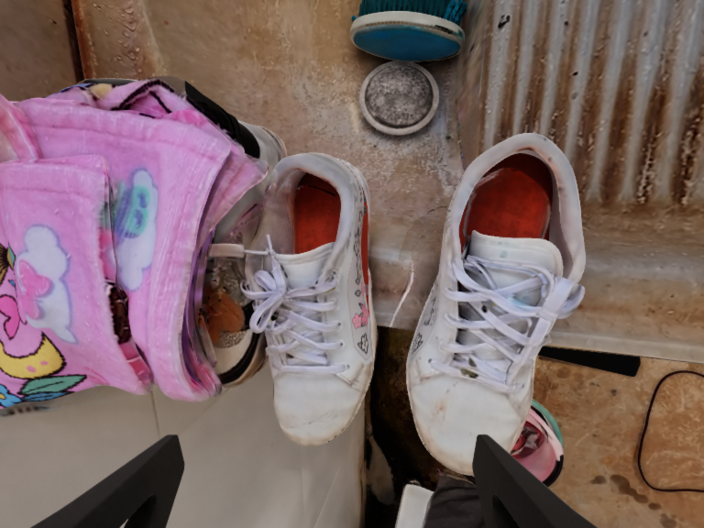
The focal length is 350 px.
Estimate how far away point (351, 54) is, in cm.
44.0
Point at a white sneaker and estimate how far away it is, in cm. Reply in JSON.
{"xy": [485, 335], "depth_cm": 19.6}
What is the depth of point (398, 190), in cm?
39.1
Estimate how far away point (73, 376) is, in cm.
24.1
